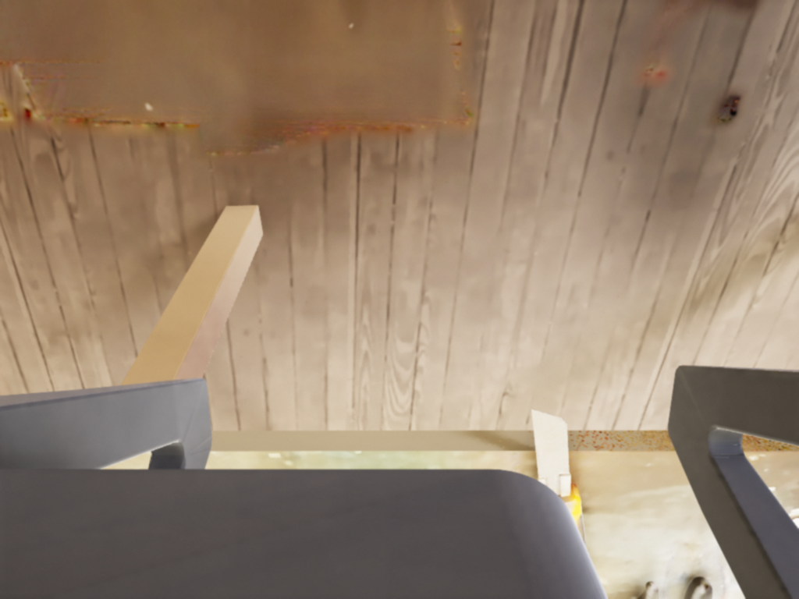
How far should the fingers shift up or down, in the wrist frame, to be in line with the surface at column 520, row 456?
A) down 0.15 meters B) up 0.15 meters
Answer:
A) down 0.15 meters
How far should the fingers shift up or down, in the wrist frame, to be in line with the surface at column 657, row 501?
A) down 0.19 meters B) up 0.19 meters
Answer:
A) down 0.19 meters
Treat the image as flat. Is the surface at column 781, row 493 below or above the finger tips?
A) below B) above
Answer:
A) below
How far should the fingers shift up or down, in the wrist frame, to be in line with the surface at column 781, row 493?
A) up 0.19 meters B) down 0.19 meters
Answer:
B) down 0.19 meters
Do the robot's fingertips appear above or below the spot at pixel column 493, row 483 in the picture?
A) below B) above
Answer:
B) above
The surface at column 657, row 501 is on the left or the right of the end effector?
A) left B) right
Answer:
B) right
